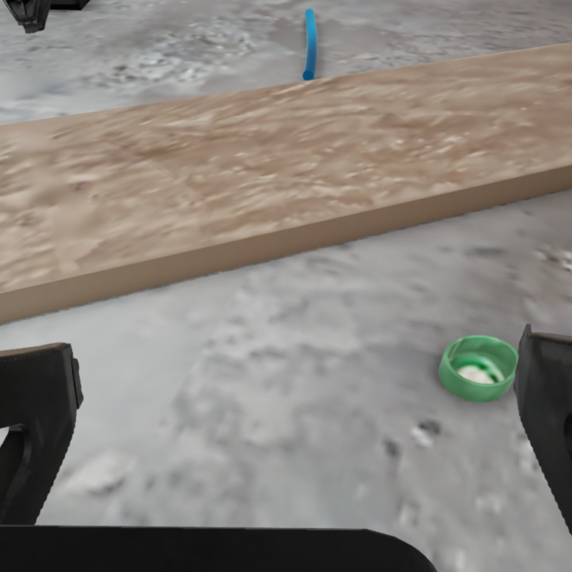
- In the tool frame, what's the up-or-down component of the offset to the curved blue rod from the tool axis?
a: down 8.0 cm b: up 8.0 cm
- b
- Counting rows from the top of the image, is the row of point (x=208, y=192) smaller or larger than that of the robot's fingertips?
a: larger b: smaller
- b
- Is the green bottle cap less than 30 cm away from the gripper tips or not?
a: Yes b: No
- a
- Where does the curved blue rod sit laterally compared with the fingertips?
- right 0.7 cm
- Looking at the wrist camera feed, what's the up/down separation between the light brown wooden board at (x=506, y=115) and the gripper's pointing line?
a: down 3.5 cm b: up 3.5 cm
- b
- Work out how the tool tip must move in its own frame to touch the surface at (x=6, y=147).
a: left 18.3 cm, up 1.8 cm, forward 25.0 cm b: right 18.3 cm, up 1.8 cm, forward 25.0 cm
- a
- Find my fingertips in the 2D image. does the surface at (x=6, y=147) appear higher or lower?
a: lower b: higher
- b
